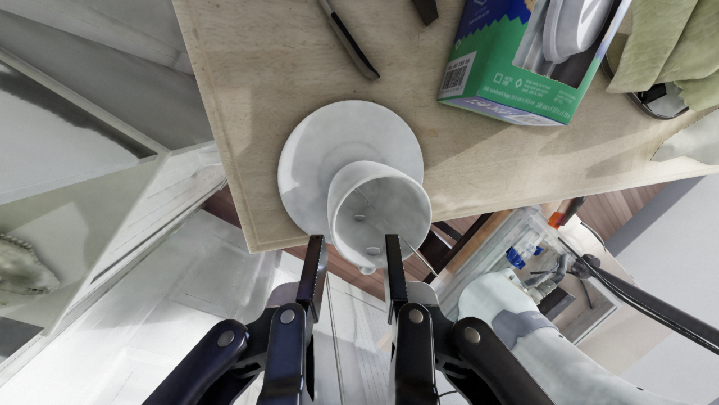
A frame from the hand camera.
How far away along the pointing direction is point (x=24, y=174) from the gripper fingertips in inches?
around 2.4in
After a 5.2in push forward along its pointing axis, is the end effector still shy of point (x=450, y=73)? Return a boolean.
true
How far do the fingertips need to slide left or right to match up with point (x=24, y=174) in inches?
left: 9.8in
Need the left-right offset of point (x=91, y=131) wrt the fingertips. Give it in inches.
left: 11.7in
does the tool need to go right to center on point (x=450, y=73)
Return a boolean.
true
